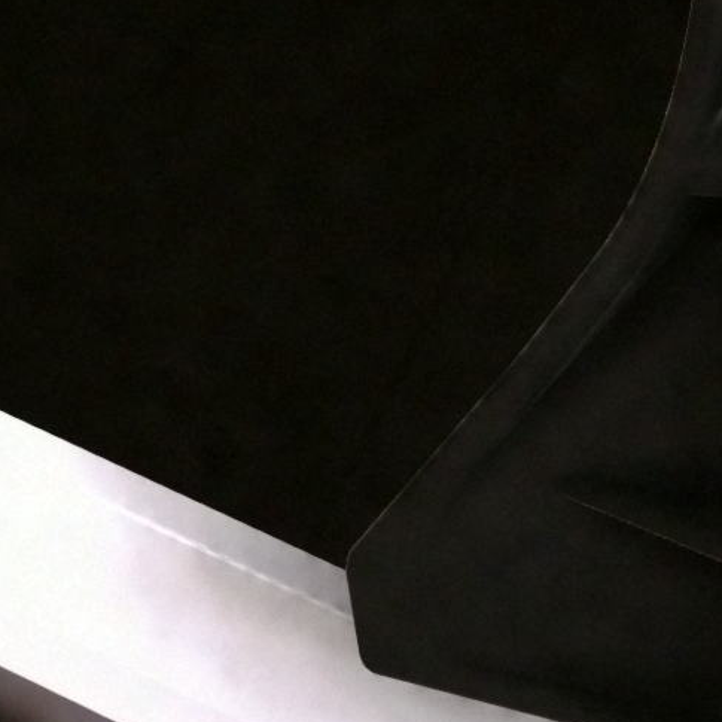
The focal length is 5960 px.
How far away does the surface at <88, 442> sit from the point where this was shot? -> About 2.43 m.
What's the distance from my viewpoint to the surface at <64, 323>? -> Estimated at 2.52 m.
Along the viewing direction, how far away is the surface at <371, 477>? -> I'd say 2.42 m.
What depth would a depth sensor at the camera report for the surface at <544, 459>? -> It's roughly 0.54 m from the lens.
